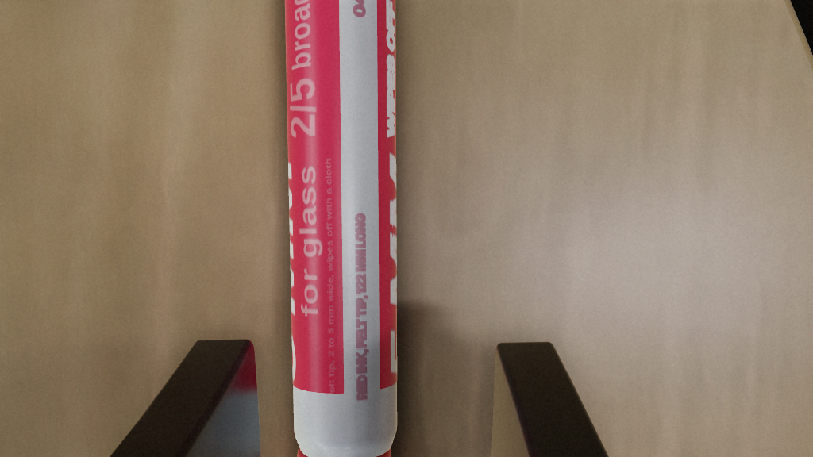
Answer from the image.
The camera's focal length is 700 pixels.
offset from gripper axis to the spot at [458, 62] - 13 mm to the right; 47 mm up
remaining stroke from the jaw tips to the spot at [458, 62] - 41 mm
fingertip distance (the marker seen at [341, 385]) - 13 mm
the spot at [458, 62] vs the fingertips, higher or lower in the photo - higher
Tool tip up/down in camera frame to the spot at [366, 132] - up
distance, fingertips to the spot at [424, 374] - 30 mm
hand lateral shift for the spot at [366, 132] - 2 mm to the left
